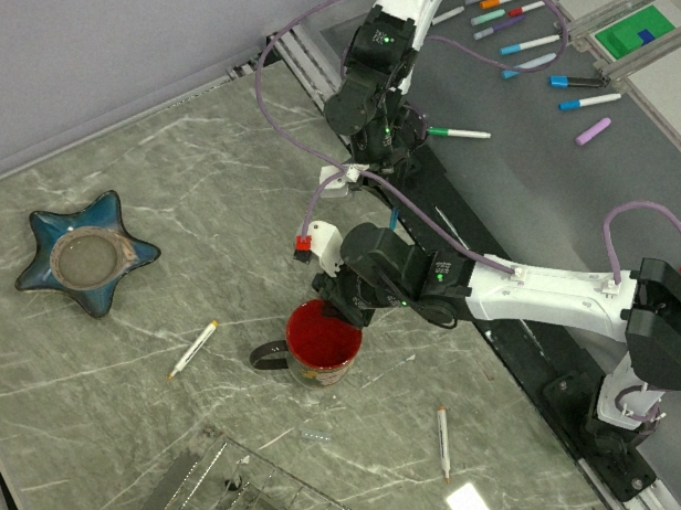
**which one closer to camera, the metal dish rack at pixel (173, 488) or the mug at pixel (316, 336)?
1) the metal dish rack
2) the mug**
1

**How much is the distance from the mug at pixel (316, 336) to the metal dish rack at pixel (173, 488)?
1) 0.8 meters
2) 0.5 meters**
2

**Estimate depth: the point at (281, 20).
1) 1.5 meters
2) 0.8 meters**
1

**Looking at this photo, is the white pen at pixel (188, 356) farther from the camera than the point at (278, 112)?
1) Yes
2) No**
2

